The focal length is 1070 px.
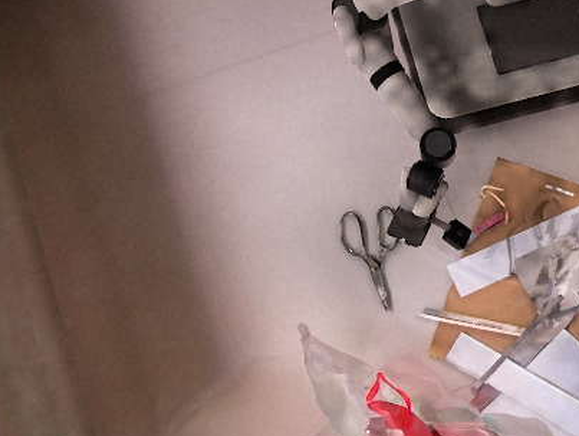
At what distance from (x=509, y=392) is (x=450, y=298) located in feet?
0.694

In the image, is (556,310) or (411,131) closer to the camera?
(411,131)

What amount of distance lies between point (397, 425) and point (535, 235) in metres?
0.475

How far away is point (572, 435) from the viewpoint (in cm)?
198.9

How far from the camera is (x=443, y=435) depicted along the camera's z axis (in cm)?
195.5

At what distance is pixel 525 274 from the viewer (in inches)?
81.95

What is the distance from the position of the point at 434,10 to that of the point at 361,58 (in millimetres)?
268

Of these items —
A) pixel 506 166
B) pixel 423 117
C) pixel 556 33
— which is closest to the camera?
pixel 423 117

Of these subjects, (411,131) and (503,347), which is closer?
(411,131)

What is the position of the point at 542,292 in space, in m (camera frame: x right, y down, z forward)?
(0.492, 0.146, 2.068)

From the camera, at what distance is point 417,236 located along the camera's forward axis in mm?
1951

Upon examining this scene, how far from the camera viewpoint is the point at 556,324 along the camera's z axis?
204.4cm

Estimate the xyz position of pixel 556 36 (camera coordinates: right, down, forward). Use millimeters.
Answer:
(510, -346, 2021)

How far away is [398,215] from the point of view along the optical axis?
6.443ft

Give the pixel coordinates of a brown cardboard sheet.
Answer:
(515, 183)

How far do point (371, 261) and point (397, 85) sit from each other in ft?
1.314

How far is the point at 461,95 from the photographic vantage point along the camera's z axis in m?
2.020

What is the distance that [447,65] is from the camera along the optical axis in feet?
6.673
